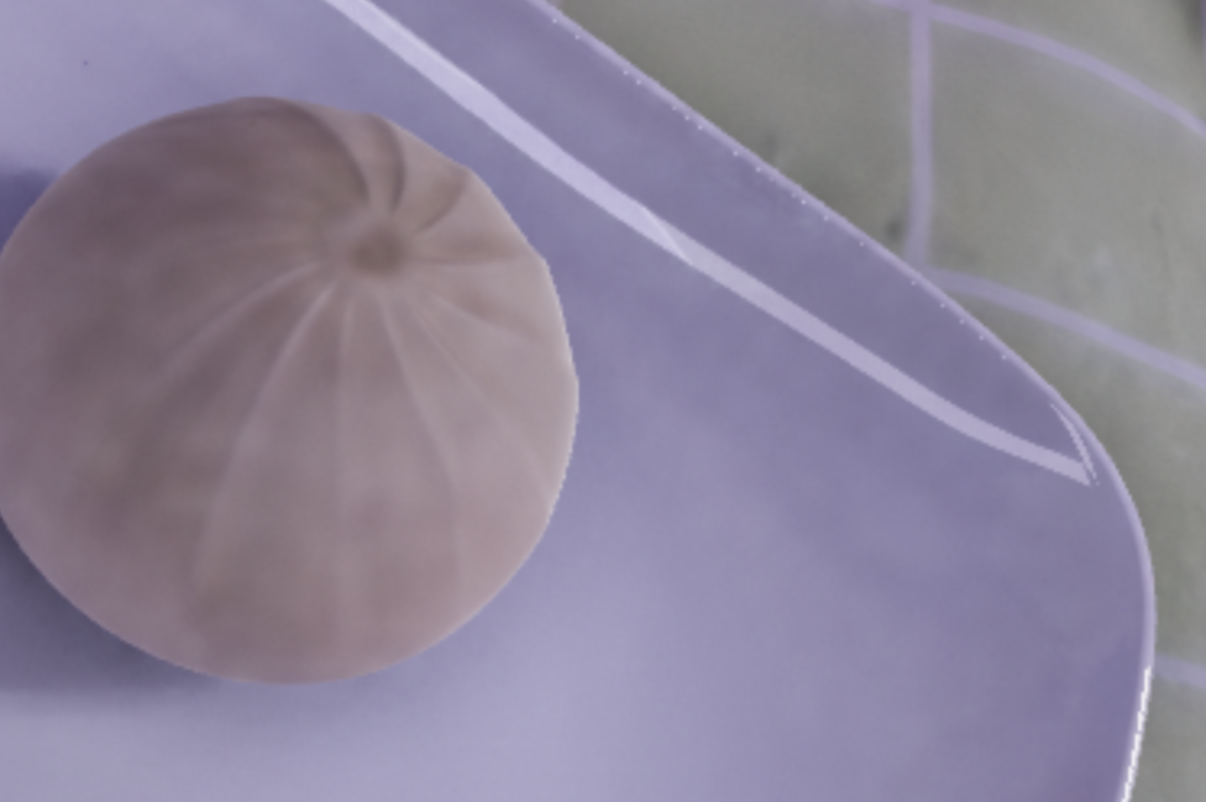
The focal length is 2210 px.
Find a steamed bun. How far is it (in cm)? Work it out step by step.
Location: (389, 383)
Opposite edges: (61, 176), (488, 602)
Size in pixels = sqrt((488 - 61)**2 + (602 - 176)**2) = 603 px
True size ~ 4.9 cm
Depth = focal length * true size / size in pixels = 2210 * 4.9 / 603 = 18.0 cm
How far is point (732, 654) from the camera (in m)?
0.218
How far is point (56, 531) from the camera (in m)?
0.174
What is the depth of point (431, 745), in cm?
20.3
